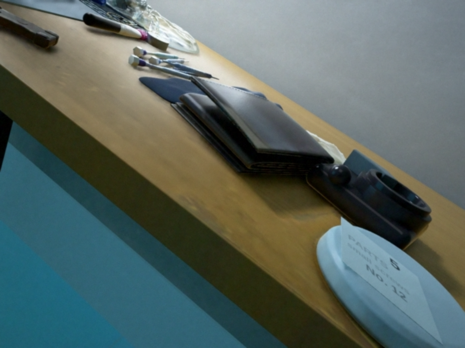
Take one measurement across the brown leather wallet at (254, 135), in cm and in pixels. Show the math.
Actual size ≈ 11.0 cm
Edges: (191, 76), (296, 174)
Size in the image = √((296 − 191)² + (174 − 76)²) = 144 px
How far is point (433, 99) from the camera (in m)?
0.548
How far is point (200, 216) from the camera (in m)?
0.159
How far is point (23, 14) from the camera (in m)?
0.278
